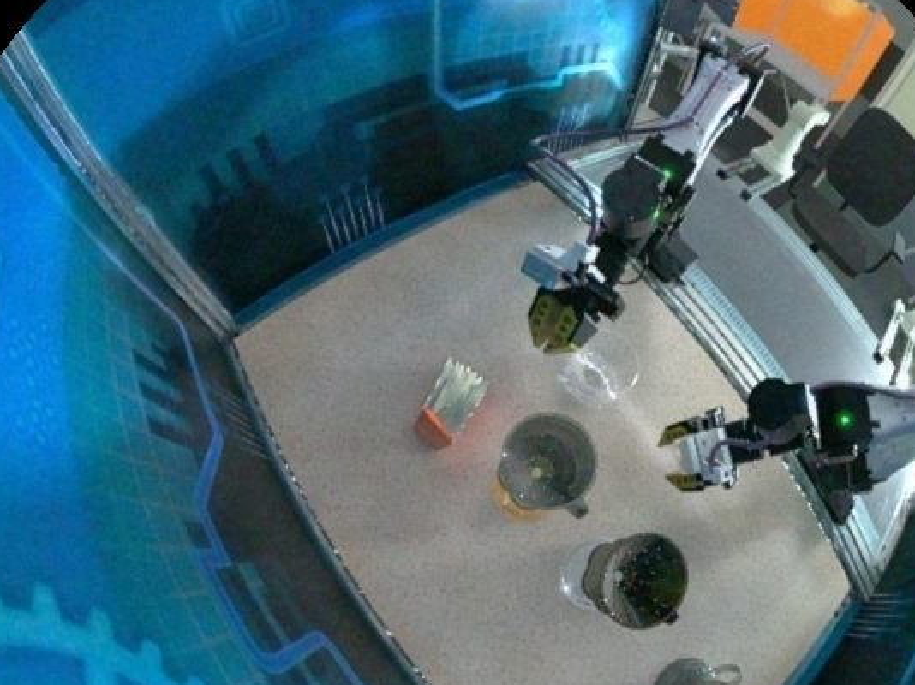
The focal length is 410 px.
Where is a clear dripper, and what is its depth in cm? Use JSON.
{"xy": [617, 365], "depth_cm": 58.3}
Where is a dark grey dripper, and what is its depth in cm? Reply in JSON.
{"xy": [566, 466], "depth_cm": 45.8}
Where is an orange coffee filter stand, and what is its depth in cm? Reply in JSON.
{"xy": [442, 435], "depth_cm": 47.1}
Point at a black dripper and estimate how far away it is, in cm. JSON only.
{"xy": [633, 605], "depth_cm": 39.1}
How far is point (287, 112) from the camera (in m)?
0.411
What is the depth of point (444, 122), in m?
0.587
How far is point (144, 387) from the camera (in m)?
0.304
